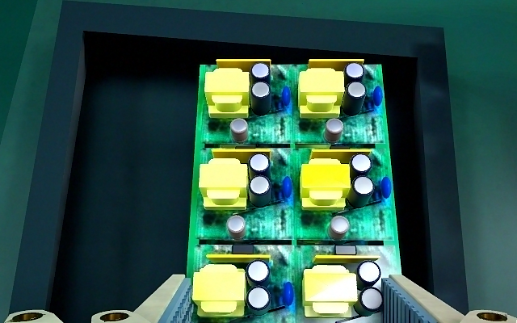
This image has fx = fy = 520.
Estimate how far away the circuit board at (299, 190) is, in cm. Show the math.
Real span ≈ 7.5 cm
Edges: (192, 190), (393, 190)
Apparent span = 393 − 192 = 201 px
Depth = focal length × real span ÷ apparent span = 520 × 7.5 ÷ 201 = 19.4 cm
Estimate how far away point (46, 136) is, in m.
0.225
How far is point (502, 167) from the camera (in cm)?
26.9
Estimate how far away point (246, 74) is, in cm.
20.2
